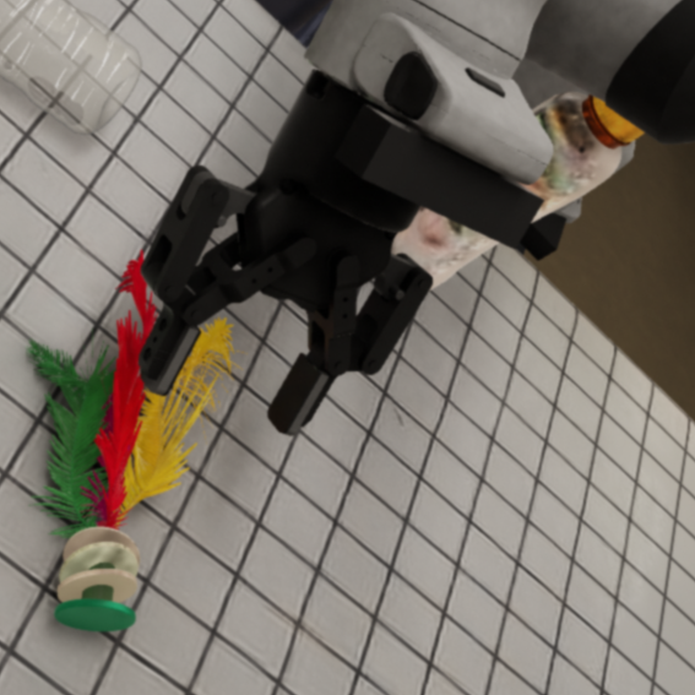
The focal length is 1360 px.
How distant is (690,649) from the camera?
1.01 m

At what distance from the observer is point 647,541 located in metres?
1.03

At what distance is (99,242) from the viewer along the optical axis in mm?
781

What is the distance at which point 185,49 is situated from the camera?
908 millimetres

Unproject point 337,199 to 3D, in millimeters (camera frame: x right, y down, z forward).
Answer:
(-4, -66, 597)

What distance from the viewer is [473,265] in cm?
103.1

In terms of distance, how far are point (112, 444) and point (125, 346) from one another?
0.05m

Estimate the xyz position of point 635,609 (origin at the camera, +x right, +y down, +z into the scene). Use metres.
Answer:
(0.206, 0.188, 0.984)

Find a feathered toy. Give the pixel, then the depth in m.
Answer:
(88, 570), 0.643 m

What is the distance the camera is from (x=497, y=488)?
36.82 inches

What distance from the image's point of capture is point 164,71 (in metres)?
0.88

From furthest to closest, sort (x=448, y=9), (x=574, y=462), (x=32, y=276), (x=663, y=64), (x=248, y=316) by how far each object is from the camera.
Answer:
(x=574, y=462) > (x=248, y=316) > (x=32, y=276) > (x=663, y=64) > (x=448, y=9)

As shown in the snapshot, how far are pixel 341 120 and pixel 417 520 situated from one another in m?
0.35

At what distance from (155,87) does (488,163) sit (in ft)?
1.23

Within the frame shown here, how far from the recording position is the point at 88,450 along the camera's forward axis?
0.69 meters

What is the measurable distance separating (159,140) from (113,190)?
63 mm

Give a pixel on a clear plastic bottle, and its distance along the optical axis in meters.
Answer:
(43,59), 0.750 meters

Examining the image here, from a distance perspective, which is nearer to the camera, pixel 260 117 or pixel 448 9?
pixel 448 9

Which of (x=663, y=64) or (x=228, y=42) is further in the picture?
(x=228, y=42)
